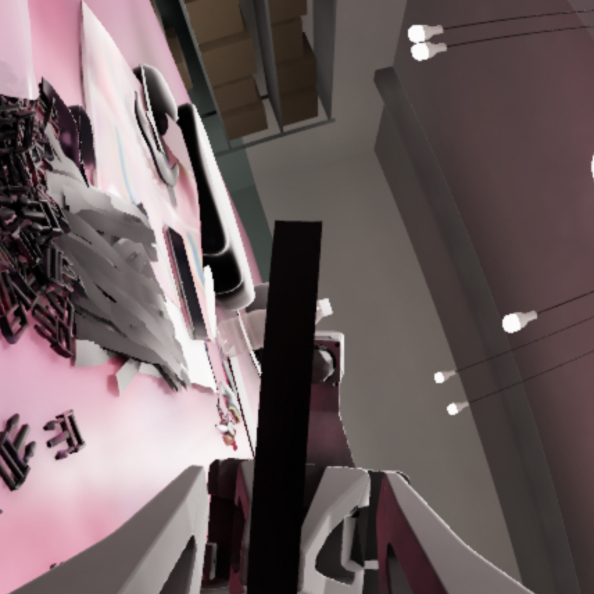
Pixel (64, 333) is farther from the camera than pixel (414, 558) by 22.6cm.
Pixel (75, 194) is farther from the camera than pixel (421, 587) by 30.0cm.
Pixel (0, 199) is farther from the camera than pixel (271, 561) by 7.9cm.
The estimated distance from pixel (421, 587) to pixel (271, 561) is 10.0cm.
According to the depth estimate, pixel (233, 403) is 79.6cm from the camera.
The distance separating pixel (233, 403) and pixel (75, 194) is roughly 50.0cm.
